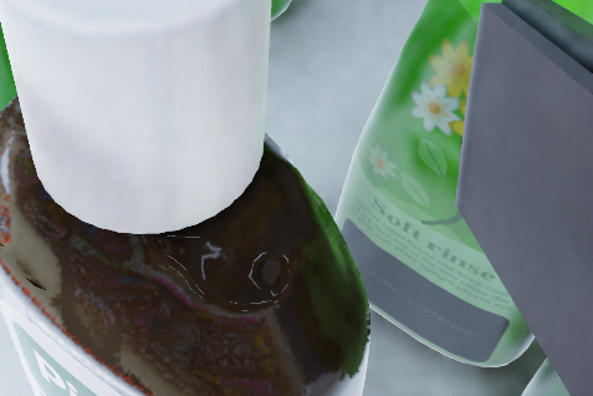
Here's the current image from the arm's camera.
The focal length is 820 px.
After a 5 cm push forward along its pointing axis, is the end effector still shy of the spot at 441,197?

Yep

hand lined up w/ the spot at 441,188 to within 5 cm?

Nope

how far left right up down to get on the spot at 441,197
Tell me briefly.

Jog 6 cm right and 6 cm down.

